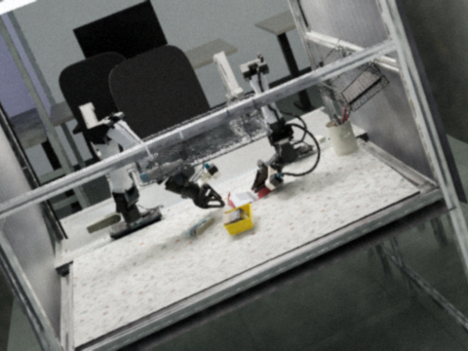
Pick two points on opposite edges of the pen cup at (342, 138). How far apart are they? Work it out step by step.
Physical size ≈ 11.4 cm
Opposite edges: (338, 125), (348, 154)
Apparent size = √((348 − 338)² + (154 − 125)²) = 31 px
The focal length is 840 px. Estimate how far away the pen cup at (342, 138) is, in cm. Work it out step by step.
Distance from the camera = focal length × physical size ÷ apparent size = 840 × 11.4 ÷ 31 = 308.9 cm
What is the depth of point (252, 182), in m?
3.096
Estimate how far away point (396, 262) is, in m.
3.457
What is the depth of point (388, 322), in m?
3.359
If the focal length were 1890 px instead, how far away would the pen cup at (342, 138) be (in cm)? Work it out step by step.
Distance from the camera = focal length × physical size ÷ apparent size = 1890 × 11.4 ÷ 31 = 695.0 cm
